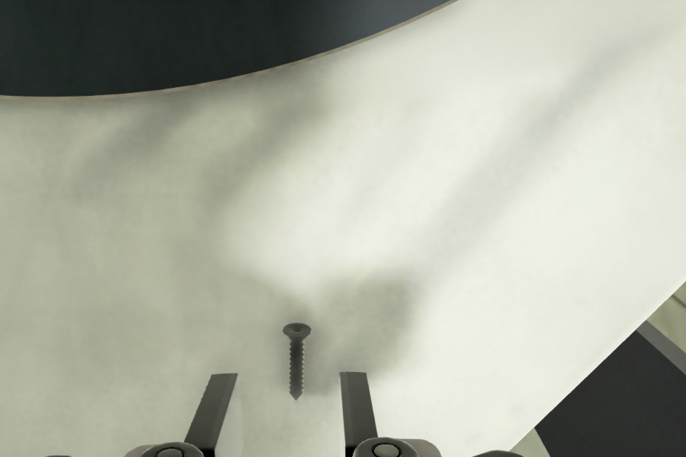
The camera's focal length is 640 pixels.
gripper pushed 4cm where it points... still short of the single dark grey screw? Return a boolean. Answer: false
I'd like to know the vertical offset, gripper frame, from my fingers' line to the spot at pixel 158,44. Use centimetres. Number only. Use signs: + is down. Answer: -8.8
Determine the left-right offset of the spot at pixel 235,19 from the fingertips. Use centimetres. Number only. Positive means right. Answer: -1.2
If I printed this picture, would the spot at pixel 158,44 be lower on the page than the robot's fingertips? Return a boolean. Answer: false
